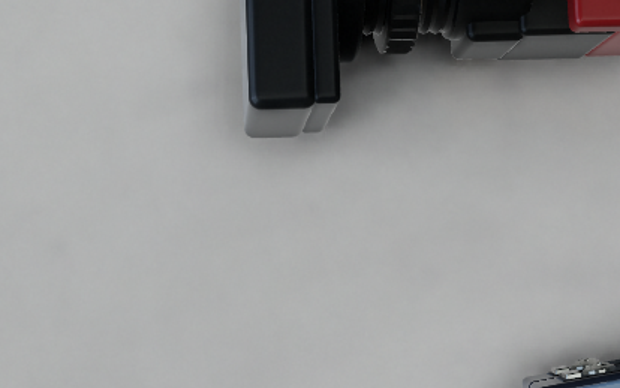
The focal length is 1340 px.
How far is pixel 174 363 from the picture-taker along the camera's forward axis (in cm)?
19.3

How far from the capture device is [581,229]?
7.70 inches

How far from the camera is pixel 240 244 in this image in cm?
19.5

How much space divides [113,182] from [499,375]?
6.3 cm

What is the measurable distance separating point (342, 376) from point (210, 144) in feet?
0.127

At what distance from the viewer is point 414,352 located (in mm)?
194

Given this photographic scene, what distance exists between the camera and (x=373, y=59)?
0.649 feet

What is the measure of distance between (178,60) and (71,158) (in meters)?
0.021

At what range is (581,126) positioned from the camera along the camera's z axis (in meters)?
0.197

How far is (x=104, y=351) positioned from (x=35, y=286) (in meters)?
0.014

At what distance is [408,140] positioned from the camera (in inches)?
7.75

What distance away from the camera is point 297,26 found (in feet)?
0.552

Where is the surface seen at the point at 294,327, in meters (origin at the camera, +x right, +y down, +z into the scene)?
(-0.002, 0.019, 0.194)

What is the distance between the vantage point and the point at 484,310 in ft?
0.638

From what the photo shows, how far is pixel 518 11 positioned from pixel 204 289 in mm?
60

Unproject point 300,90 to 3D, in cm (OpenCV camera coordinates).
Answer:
(-0.1, -1.3, 16.7)

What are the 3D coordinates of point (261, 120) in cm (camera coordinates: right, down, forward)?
(-0.6, -1.0, 17.7)
